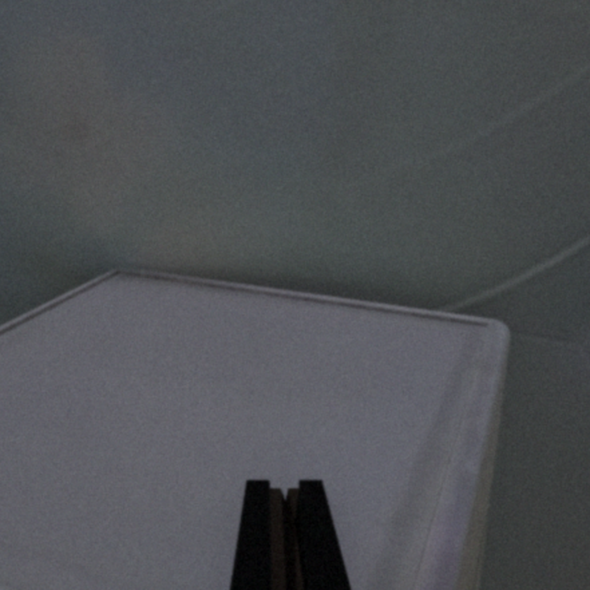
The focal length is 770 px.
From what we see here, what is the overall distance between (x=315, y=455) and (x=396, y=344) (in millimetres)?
81

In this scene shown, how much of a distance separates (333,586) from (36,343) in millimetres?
189

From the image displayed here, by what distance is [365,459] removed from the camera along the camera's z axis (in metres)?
0.203

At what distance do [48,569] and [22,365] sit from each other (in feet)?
0.345

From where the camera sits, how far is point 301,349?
26.8 cm

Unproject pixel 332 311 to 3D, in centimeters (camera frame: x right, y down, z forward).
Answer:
(1.5, 0.7, 30.4)

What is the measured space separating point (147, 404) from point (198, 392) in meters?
0.017

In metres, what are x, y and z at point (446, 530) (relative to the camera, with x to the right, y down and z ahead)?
(0.034, 0.053, 0.174)

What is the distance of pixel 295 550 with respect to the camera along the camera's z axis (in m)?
0.118

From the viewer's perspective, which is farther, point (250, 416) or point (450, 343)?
point (450, 343)

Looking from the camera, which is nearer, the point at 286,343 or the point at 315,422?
the point at 315,422

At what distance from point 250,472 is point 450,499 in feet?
0.162

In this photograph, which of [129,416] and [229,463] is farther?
[129,416]

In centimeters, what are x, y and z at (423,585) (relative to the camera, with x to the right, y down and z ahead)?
(2.6, 5.9, 15.7)

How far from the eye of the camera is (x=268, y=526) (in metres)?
0.122

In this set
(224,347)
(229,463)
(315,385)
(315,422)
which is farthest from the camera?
(224,347)

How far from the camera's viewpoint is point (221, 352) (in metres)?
0.265

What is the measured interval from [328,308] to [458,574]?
5.98 inches

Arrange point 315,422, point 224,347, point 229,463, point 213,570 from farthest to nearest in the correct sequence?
1. point 224,347
2. point 315,422
3. point 229,463
4. point 213,570

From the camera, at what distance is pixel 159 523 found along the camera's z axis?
0.175 m

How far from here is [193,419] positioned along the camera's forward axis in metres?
0.220

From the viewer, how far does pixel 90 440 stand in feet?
0.682

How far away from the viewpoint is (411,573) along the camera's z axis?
162mm
